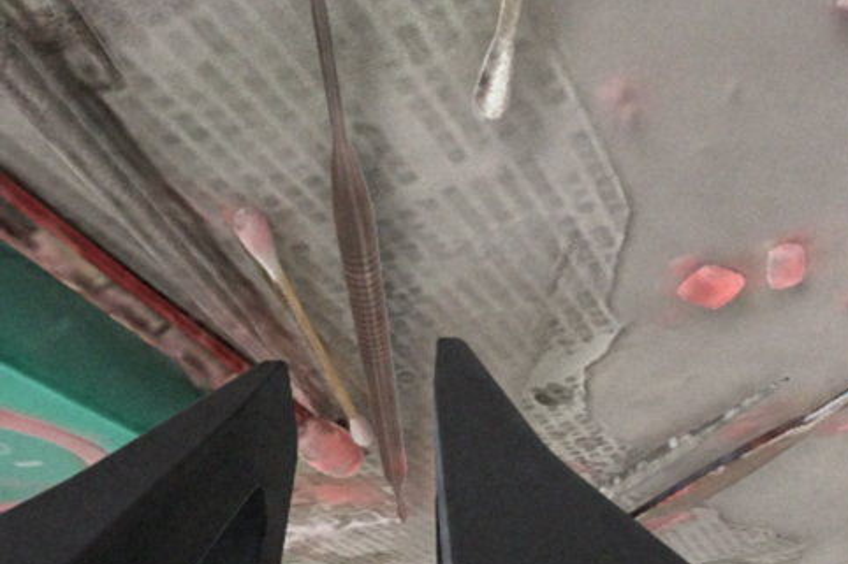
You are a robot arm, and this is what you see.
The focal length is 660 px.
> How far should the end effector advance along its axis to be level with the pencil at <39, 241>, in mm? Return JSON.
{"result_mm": 25}
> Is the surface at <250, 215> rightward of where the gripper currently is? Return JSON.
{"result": false}
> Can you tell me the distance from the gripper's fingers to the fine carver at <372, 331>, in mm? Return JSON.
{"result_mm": 36}
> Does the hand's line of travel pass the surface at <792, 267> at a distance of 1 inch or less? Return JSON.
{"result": false}
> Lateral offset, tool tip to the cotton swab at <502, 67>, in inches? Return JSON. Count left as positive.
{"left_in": -0.7}
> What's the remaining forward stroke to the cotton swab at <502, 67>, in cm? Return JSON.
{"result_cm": 1.7}
